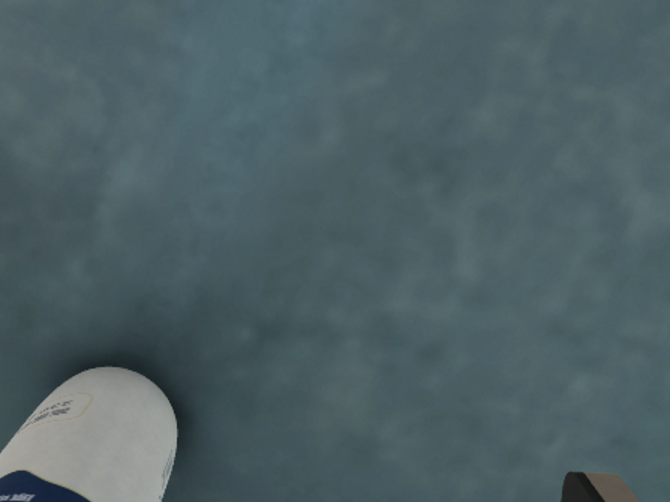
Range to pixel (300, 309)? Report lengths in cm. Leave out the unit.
33.5
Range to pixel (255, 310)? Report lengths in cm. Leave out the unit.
33.4
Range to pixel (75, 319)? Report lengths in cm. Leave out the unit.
33.2
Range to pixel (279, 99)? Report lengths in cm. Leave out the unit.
32.4
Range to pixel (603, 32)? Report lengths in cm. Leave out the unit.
32.5
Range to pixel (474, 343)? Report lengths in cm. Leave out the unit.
34.0
